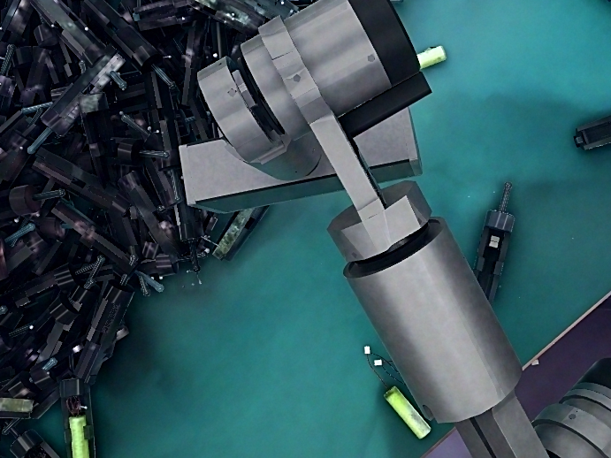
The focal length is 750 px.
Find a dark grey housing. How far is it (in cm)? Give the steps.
Location: (483, 266)
Edges: (480, 238), (507, 245)
Size in pixels = √((507 − 480)² + (245 − 238)²) = 28 px
Actual size ≈ 2.6 cm
Depth = focal length × actual size / size in pixels = 750 × 2.6 / 28 = 69.6 cm
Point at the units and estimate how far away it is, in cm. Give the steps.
Location: (82, 441)
Edges: (62, 418), (91, 416)
Size in pixels = √((91 − 62)² + (418 − 416)²) = 29 px
Actual size ≈ 2.7 cm
Depth = focal length × actual size / size in pixels = 750 × 2.7 / 29 = 69.8 cm
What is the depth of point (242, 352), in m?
0.720
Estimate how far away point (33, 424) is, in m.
0.722
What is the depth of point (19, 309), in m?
0.709
